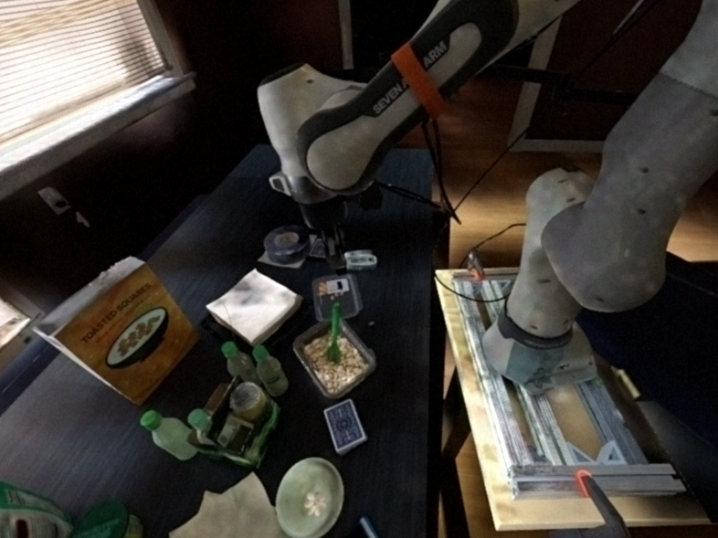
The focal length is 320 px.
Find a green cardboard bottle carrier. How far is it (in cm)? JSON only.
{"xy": [249, 456], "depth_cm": 58.1}
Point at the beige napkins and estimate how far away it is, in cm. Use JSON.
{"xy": [232, 531], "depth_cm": 55.4}
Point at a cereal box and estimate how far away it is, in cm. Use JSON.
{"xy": [98, 319], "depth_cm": 60.0}
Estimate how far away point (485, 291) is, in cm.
84.1
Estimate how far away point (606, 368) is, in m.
0.708
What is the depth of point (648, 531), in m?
1.088
